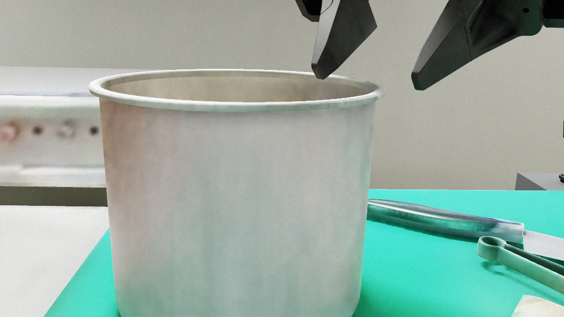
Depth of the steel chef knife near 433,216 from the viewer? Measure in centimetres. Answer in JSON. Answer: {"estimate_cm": 41.9}
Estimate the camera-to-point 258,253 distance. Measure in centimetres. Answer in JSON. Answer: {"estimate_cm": 23.7}
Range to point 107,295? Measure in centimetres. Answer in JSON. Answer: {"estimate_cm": 31.4}
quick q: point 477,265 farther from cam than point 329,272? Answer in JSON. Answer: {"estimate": true}
